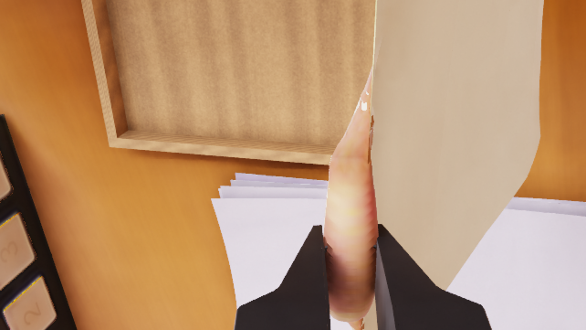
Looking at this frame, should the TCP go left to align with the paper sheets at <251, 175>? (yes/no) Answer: yes
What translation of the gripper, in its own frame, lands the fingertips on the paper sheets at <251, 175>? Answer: 0.059 m to the left; 0.128 m down; 0.295 m forward
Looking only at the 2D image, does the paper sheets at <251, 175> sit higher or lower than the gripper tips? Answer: higher
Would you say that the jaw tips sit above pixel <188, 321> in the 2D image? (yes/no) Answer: yes
